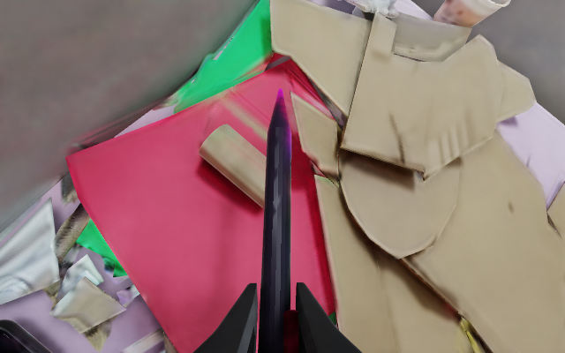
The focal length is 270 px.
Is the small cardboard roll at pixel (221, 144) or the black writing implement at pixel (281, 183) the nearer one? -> black writing implement
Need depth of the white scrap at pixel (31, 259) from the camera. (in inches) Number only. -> 6.9
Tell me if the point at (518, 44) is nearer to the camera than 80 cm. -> Yes
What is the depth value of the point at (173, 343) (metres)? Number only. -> 0.186
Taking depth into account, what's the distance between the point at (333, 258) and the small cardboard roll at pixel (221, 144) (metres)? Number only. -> 0.131
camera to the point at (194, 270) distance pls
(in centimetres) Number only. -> 20.3
